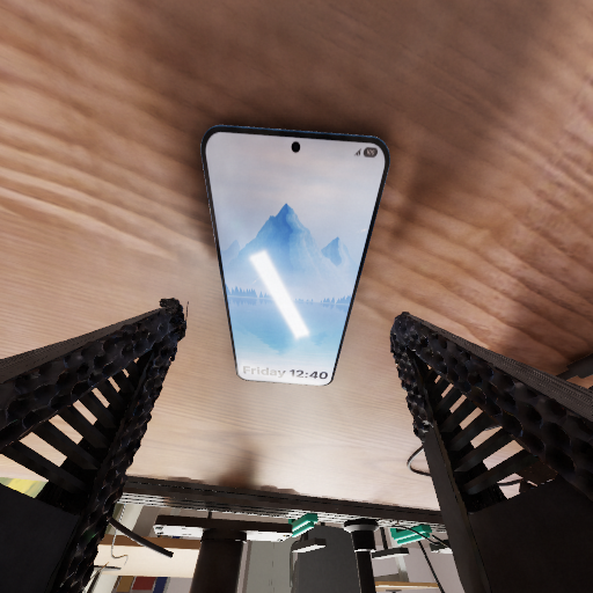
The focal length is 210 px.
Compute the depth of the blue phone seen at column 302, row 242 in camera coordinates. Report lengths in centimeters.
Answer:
about 10.1 cm
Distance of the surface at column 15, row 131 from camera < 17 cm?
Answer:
yep
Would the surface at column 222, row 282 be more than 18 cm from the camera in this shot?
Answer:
nope
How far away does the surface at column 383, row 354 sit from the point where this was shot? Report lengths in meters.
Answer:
about 0.160 m
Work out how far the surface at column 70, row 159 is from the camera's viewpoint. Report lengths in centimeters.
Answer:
about 9.1 cm
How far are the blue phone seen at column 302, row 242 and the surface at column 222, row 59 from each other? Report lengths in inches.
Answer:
about 2.8 in
